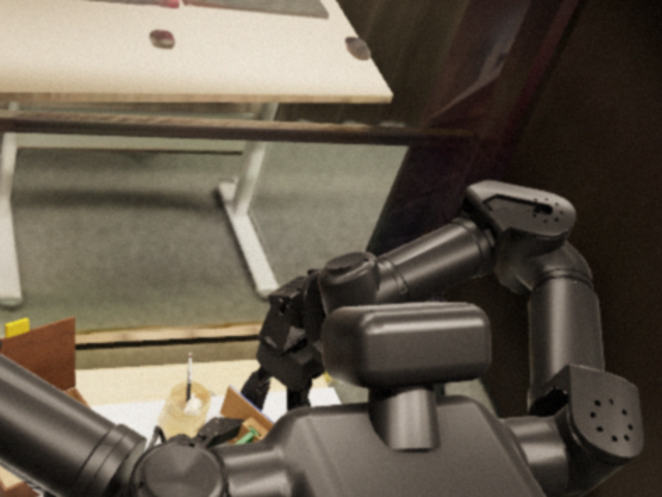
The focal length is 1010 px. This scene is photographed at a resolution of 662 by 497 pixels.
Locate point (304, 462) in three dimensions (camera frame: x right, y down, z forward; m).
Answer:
(-0.025, 0.200, 0.939)

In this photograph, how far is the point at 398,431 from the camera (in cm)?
96.9

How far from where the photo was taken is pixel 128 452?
907 millimetres

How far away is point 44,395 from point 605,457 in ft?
1.868

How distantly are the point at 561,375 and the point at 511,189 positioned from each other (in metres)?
0.277

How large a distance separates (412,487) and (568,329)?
0.356 meters

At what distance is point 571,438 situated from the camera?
107.0 centimetres

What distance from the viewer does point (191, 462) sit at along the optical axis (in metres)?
0.902

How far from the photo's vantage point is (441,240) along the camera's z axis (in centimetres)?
127.1

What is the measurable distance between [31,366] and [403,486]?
0.823 meters

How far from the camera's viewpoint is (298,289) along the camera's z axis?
1.261 metres

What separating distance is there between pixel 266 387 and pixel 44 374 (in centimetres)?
39.4

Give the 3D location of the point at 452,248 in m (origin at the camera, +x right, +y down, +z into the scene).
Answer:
(0.151, 0.000, 1.266)

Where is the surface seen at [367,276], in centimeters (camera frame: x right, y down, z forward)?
(4.3, 3.3, 119.4)

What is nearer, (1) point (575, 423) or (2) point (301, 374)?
(1) point (575, 423)

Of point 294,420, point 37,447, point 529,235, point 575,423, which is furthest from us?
point 529,235

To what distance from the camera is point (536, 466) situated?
1048 mm

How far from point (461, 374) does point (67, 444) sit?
0.376 m

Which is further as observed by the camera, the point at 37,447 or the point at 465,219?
the point at 465,219

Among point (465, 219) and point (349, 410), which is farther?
point (465, 219)

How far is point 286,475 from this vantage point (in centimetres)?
93.7

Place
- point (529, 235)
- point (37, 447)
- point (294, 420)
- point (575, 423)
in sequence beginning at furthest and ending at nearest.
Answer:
1. point (529, 235)
2. point (575, 423)
3. point (294, 420)
4. point (37, 447)

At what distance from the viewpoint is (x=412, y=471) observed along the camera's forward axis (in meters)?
0.950
